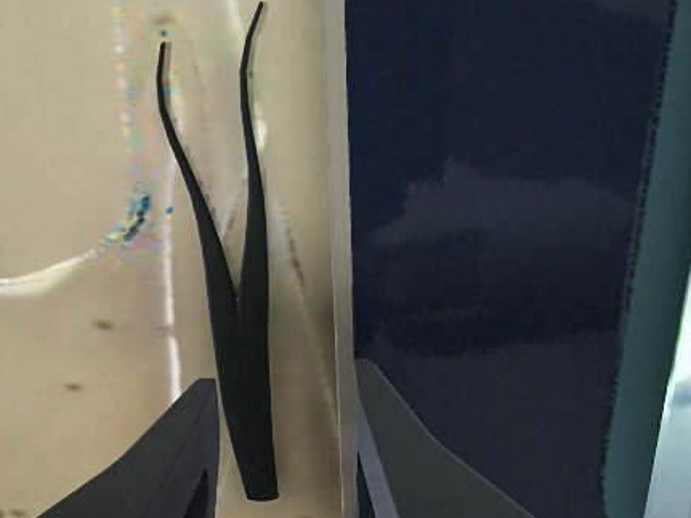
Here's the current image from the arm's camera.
### Can you tell how far pixel x=401, y=93 is from the camera? Give it in m. No need to be exact. Just the number.
0.14

### Can you tell how far the black tweezers at pixel x=246, y=395 is from the camera? Give it in m. No need to be exact. Just the number.
0.18

### Can you tell how far pixel x=260, y=228 is from the camera? Give it in m. No need to be exact. Just the number.
0.16

### Can you tell how far pixel x=441, y=422 is from the camera? Give it in m. No need to be exact. Just the number.
0.18

### Can you tell how far pixel x=505, y=376 is from the camera? Give it in m. No need to be exact. Just the number.
0.17

### Can you tell how far pixel x=61, y=515 is from the camera? Give it in m. No need to be exact. Just the number.
0.08

### Estimate how far from the lens pixel x=417, y=146 is. Give it in m. No need to be exact. Just the number.
0.14

### How far are the black tweezers at pixel x=246, y=395 and pixel x=561, y=209 from each other? Give it in m. No need to be exact. Just the number.
0.08

